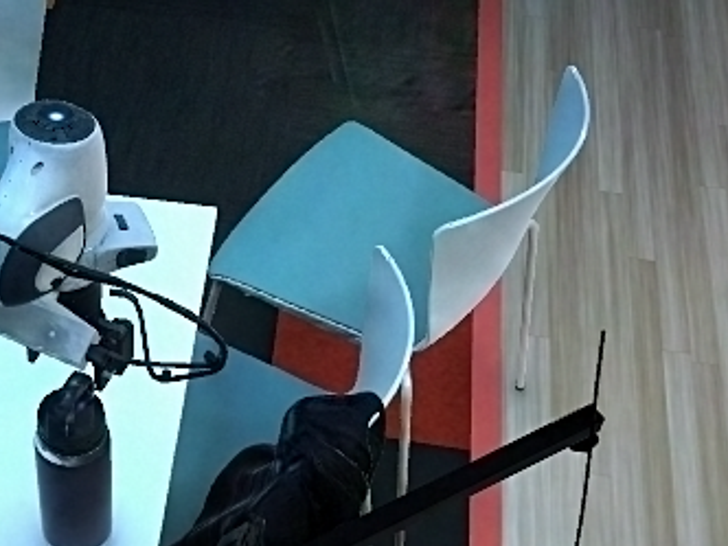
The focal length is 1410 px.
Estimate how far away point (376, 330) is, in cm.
200.2
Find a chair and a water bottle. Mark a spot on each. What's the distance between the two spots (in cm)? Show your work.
Chair: at (345, 185), depth ≈ 247.6 cm
Water bottle: at (64, 487), depth ≈ 156.6 cm
Offset across the image ≈ 64.4 cm
Depth offset = 247.6 − 156.6 = 91.0 cm
Total distance = √(offset across the image² + depth offset²) = √(64.4² + 91.0²) = 111.5 cm
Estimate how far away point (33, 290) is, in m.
1.19
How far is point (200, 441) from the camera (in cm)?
213.3
